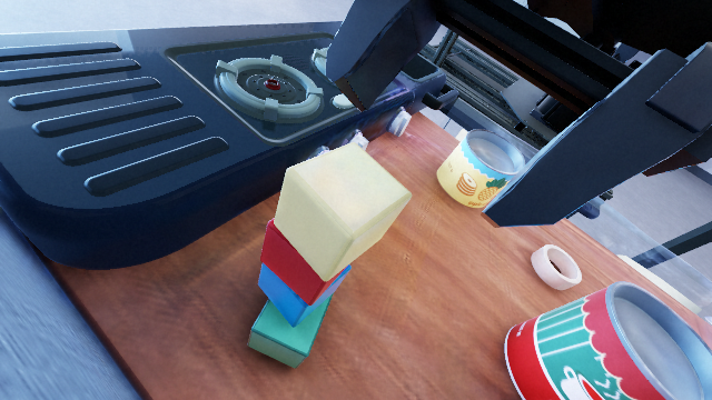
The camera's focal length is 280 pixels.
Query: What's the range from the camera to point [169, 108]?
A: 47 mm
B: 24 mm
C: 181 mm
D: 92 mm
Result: C
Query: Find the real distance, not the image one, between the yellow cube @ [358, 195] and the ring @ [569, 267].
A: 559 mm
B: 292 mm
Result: B
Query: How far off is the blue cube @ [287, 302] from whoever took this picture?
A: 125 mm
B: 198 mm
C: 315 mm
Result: A
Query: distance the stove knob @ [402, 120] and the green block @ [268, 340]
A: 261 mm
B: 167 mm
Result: A
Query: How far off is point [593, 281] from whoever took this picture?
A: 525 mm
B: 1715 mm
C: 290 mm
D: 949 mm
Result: C
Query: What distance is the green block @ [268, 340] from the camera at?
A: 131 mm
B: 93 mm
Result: A
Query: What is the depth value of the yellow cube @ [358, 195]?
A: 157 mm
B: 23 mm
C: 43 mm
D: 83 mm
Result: D
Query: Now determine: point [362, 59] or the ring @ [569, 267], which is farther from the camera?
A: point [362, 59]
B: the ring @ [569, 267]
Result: B
